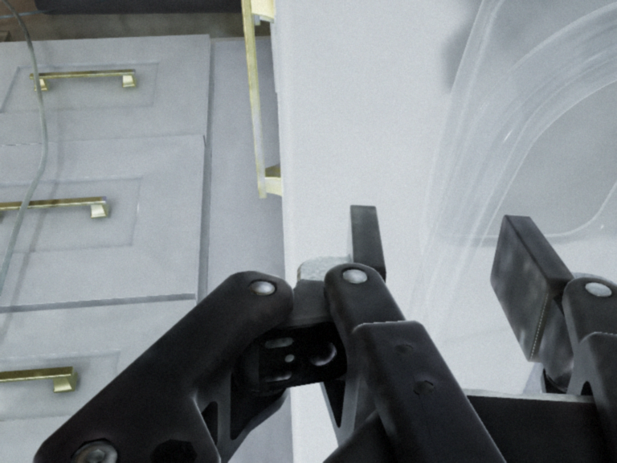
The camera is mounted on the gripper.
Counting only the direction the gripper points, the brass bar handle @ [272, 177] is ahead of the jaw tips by 233 mm.
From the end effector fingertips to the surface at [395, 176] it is 57 mm.
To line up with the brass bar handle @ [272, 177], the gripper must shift left.
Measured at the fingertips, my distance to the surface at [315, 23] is 69 mm.
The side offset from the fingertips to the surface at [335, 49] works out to 27 mm left.
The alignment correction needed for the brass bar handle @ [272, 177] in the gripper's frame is 63 mm left and 71 mm down.
